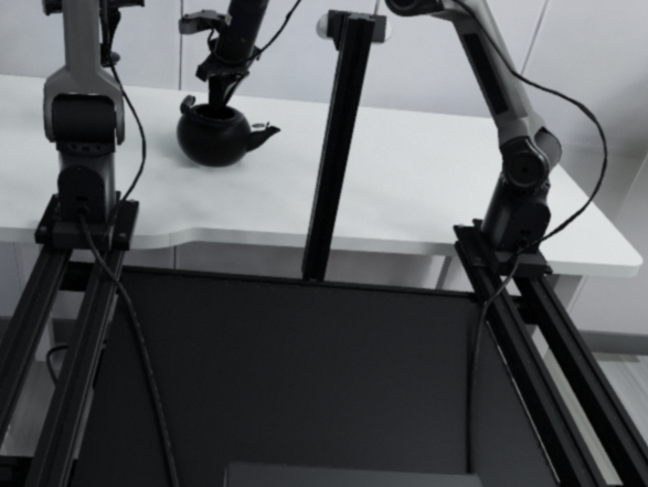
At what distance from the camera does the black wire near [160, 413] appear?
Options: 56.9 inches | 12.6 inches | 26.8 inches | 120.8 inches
26.8 inches
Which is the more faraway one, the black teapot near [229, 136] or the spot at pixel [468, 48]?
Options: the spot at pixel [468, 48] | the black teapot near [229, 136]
the black teapot near [229, 136]
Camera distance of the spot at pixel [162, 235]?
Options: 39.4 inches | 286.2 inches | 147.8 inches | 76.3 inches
39.4 inches
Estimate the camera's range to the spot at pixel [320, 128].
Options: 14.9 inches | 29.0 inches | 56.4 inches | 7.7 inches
56.4 inches
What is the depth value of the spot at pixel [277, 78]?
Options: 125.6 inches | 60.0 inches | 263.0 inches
60.0 inches
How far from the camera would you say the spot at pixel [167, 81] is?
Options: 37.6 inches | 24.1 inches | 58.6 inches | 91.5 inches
58.6 inches
